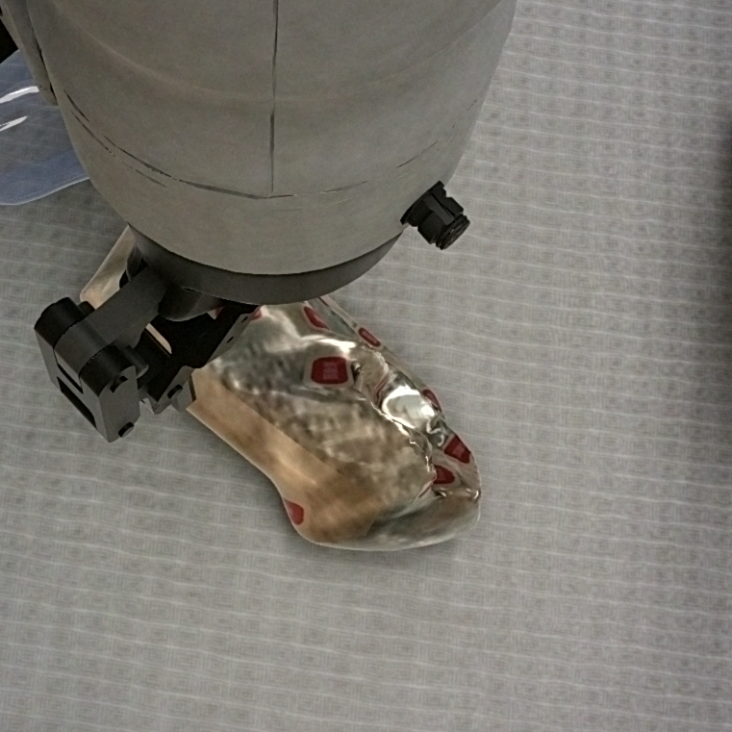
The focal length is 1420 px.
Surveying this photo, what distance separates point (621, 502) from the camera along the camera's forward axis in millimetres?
540

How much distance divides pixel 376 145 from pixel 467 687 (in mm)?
325

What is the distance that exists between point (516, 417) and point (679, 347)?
0.07 m

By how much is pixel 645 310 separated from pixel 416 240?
94 mm

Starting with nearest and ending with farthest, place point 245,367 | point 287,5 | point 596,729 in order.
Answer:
point 287,5, point 245,367, point 596,729

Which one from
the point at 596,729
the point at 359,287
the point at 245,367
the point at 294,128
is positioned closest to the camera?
the point at 294,128

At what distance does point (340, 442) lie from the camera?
1.560 ft

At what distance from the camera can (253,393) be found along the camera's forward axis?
0.48 metres

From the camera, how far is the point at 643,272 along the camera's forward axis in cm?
56.3

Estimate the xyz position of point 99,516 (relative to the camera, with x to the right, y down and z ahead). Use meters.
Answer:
(-0.099, 0.056, 0.524)

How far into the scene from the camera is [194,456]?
53.2cm

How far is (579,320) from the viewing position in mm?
556

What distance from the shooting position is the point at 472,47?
23.5cm

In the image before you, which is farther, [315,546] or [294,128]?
[315,546]

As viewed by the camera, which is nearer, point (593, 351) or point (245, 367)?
point (245, 367)

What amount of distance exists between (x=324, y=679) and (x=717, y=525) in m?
0.16

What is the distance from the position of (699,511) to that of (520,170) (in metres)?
0.15

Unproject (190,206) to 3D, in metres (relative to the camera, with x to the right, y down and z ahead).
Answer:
(-0.032, -0.029, 0.254)

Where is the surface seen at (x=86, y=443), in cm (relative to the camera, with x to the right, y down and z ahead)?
(-10.5, 2.9, 53.0)

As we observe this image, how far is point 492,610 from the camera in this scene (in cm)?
52.7

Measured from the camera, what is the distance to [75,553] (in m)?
0.52

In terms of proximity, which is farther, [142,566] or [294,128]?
[142,566]

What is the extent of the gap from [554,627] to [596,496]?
0.171ft
